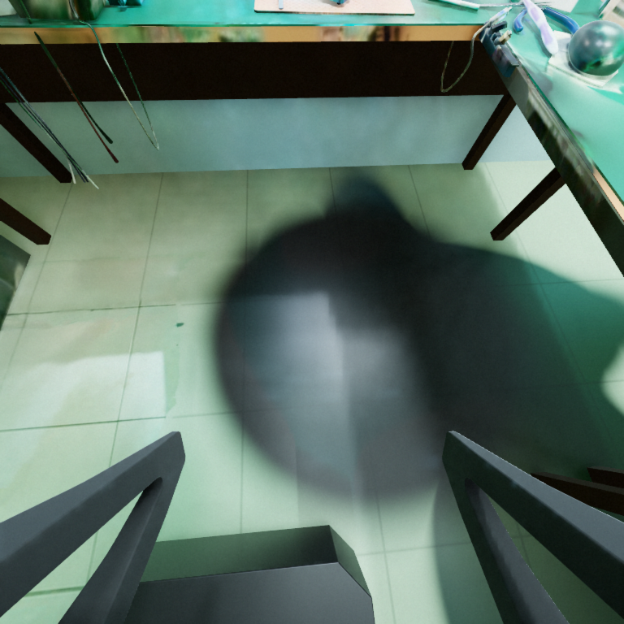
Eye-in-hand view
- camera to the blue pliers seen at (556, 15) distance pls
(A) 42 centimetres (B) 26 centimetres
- (A) 42 centimetres
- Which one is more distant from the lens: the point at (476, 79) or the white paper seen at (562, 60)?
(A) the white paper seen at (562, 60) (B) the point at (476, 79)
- (B) the point at (476, 79)
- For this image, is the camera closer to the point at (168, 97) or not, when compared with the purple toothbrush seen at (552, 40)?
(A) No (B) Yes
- (A) No
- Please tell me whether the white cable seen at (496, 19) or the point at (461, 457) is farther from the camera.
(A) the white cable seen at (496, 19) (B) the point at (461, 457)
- (A) the white cable seen at (496, 19)
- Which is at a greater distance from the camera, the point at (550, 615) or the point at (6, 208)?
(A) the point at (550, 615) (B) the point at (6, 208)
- (B) the point at (6, 208)
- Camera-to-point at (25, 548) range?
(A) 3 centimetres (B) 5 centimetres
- (B) 5 centimetres
